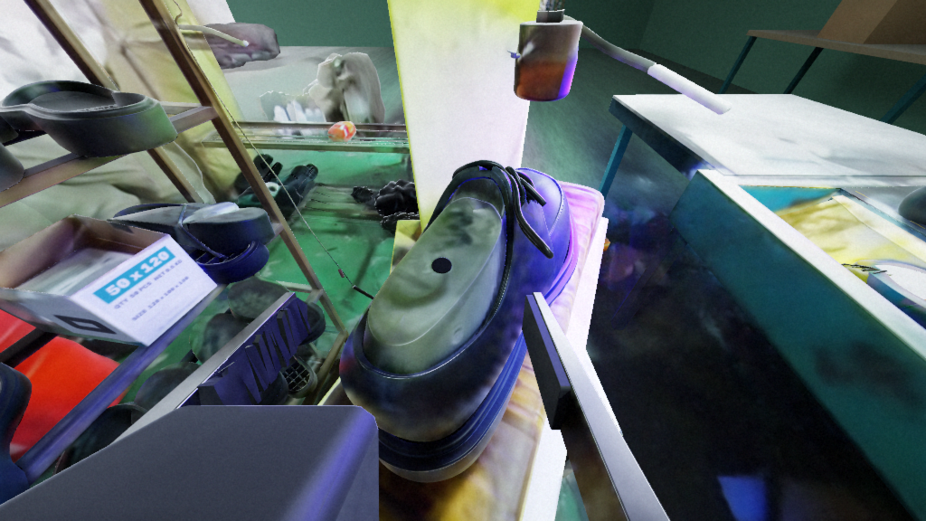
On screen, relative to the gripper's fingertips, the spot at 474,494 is lower.
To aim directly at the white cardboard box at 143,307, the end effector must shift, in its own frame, down.
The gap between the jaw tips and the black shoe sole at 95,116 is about 15.3 inches.
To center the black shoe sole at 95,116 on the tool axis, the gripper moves 12.8 inches to the left and 3.3 inches up.
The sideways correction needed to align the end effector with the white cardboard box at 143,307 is 15.1 inches to the left.
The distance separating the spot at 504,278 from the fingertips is 2.1 inches.
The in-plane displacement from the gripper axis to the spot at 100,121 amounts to 12.7 inches to the left and 3.1 inches up.
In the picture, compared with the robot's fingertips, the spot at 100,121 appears higher.
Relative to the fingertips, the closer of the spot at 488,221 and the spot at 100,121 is the spot at 488,221.
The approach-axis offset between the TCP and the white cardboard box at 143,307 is 7.4 inches.
